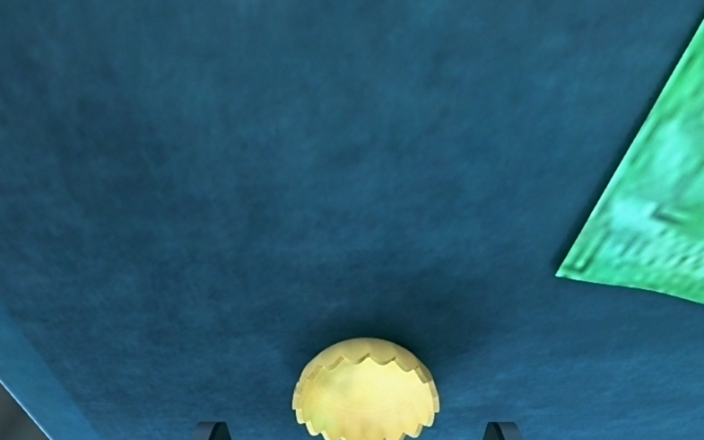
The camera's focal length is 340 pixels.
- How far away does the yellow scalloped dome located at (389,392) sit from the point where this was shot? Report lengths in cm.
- Approximately 12.7 cm
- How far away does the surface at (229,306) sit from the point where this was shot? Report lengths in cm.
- Approximately 11.7 cm
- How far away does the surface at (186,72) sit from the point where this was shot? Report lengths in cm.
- Approximately 8.2 cm
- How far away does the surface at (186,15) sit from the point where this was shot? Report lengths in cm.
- Approximately 7.6 cm
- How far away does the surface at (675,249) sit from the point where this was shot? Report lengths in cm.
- Approximately 9.7 cm
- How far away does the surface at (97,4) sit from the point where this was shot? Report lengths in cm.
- Approximately 7.6 cm
